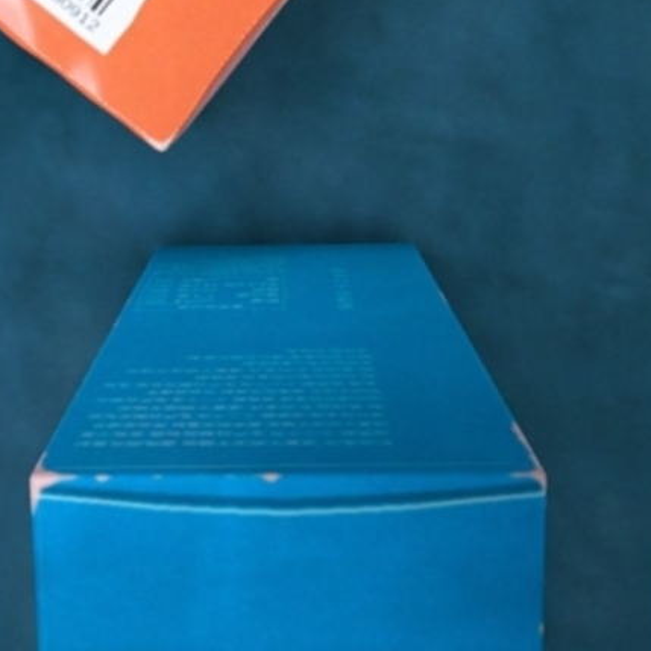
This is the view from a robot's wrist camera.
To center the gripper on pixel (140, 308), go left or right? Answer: left
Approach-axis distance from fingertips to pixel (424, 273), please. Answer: 8.7 cm
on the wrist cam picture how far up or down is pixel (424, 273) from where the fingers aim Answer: up 2.0 cm
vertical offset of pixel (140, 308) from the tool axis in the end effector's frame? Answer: up 1.9 cm
